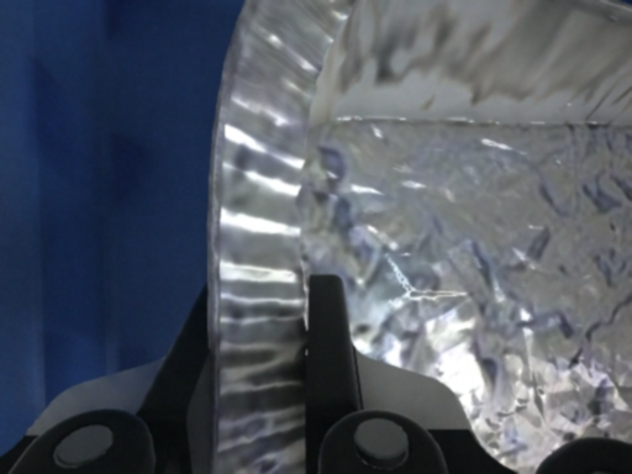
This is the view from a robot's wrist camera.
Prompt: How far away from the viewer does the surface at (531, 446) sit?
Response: about 0.136 meters

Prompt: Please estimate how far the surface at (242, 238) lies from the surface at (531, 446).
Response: about 0.124 meters

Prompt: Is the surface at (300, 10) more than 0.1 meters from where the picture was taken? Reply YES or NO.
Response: NO

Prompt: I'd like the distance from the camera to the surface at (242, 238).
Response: about 0.062 meters

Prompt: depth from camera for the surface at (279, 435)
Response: about 0.065 meters

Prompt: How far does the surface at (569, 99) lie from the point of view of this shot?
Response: about 0.127 meters

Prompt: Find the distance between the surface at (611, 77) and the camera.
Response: about 0.120 meters

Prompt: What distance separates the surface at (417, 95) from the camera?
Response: about 0.109 meters

